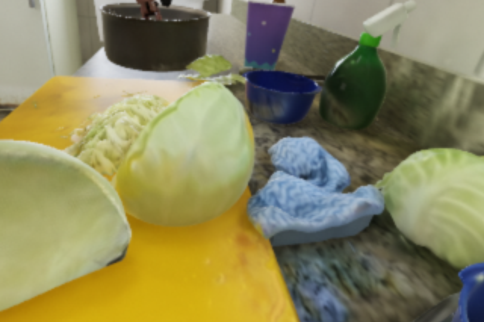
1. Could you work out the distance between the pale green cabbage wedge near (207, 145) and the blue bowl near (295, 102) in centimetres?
~23.6 cm
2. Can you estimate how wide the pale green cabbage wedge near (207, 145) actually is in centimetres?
~12.3 cm
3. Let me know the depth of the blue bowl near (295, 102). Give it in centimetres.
~40.2 cm
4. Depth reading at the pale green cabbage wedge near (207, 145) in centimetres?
~20.7 cm
